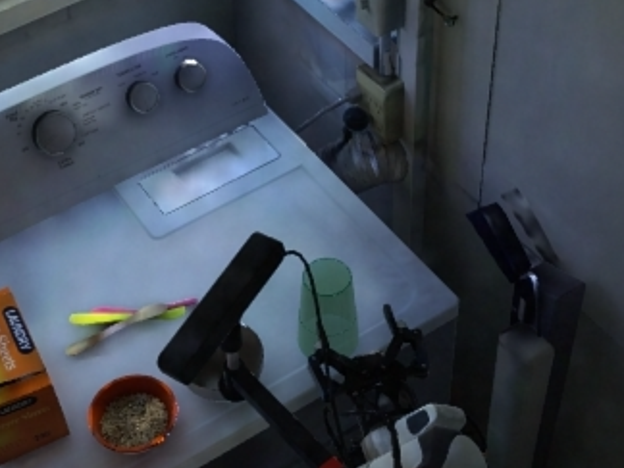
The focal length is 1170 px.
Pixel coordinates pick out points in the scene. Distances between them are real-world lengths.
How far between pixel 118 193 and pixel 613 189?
76.2 centimetres

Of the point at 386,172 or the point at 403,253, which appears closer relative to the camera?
the point at 403,253

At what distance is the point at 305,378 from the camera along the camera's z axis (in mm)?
1607

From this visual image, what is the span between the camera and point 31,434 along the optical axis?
1.52m

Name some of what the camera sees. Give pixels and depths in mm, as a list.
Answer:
- dial (45, 128): 1765 mm

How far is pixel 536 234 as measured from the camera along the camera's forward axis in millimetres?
1752

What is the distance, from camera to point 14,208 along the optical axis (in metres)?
1.79

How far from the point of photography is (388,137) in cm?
187.8

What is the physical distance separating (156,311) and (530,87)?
60.7cm

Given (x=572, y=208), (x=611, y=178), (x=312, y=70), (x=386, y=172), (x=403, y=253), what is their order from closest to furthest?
(x=611, y=178) → (x=572, y=208) → (x=403, y=253) → (x=386, y=172) → (x=312, y=70)

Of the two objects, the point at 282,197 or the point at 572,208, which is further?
the point at 282,197

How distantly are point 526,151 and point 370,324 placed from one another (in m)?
0.33

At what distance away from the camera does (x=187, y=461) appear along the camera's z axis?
152.8cm

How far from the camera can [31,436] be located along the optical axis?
1.52 m

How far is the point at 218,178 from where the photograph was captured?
186.6 centimetres

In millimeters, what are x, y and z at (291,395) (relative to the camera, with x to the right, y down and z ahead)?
(-28, 218, 1589)

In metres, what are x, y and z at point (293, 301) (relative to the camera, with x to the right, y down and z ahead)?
(-0.027, 0.097, 1.700)

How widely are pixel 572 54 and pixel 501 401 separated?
593 millimetres
